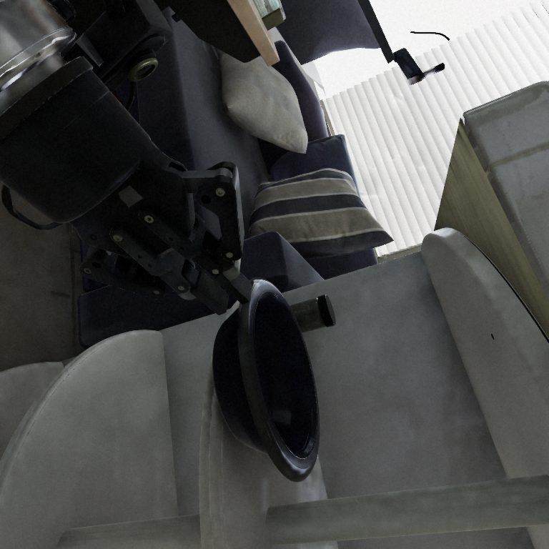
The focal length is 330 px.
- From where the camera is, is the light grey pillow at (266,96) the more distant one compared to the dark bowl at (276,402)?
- Yes
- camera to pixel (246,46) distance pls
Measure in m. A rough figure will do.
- 0.63 meters
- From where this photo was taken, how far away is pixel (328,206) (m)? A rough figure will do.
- 1.06 meters
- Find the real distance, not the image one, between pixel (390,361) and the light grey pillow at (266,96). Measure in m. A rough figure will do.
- 1.07 meters
